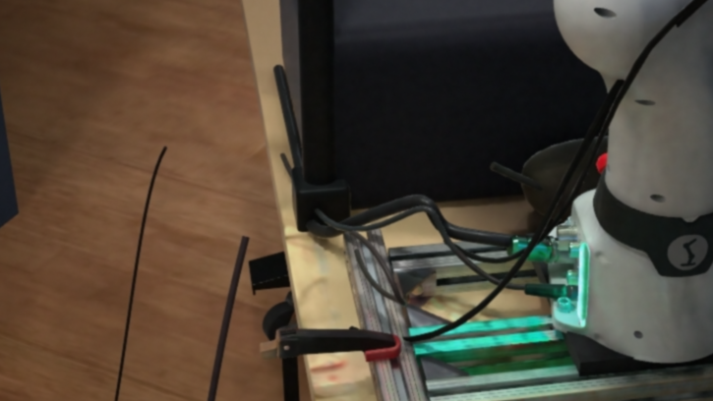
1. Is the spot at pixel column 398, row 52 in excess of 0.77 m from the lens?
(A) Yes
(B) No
A
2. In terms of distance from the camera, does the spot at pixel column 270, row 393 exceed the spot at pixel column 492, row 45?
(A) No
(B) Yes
B
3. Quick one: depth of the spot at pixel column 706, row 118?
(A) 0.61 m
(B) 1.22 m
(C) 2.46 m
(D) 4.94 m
B
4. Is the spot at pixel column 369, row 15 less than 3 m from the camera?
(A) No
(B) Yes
B
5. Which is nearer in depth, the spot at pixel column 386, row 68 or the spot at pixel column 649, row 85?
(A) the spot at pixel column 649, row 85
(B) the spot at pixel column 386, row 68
A
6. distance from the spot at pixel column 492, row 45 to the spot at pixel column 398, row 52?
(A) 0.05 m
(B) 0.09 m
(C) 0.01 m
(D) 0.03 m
B
